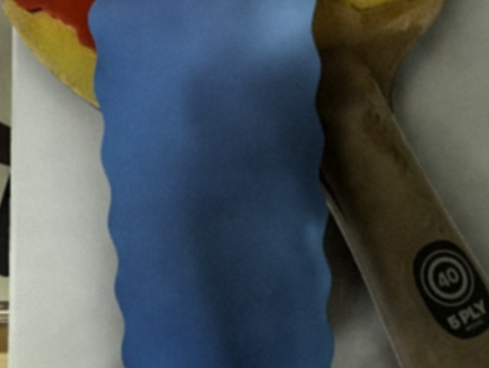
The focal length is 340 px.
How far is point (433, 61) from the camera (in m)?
0.116
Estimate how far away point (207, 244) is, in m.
0.081
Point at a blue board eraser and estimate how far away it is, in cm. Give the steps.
Location: (178, 155)
Opposite edges: (107, 212), (324, 197)
Span in pixels = sqrt((324 - 107)^2 + (212 - 197)^2) = 218 px
Physical span ≈ 5.1 cm
Distance = focal length * physical span / span in pixels = 340 * 5.1 / 218 = 8.0 cm
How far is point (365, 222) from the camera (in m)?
0.092
